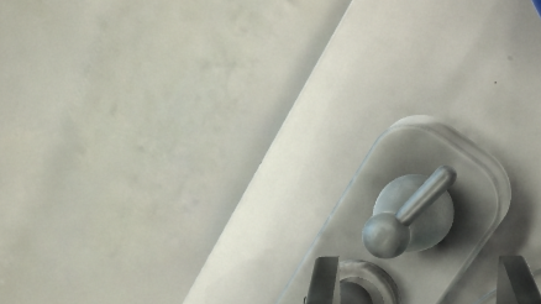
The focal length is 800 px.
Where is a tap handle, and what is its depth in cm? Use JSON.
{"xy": [427, 202], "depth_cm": 25.9}
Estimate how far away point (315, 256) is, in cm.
32.7
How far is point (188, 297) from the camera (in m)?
0.374
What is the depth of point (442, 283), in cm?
31.3
